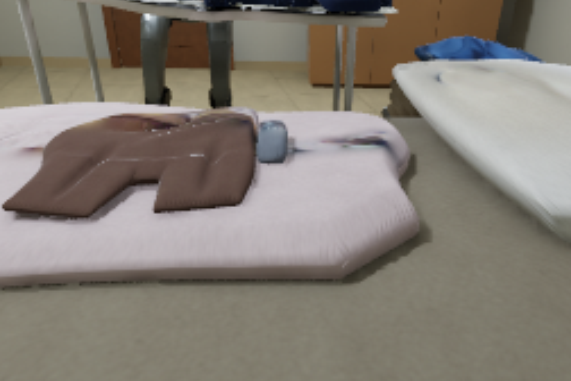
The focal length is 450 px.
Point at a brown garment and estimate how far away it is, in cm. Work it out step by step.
Pixel: (195, 155)
Opposite edges: (39, 169), (255, 156)
Apparent size = sqrt((255 - 39)^2 + (169 - 156)^2) = 216 px
Real size ≈ 31.3 cm
Depth = focal length * real size / apparent size = 450 * 31.3 / 216 = 65.2 cm
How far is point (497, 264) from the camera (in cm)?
58.1
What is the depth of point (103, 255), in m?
0.529
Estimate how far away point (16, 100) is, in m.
2.727
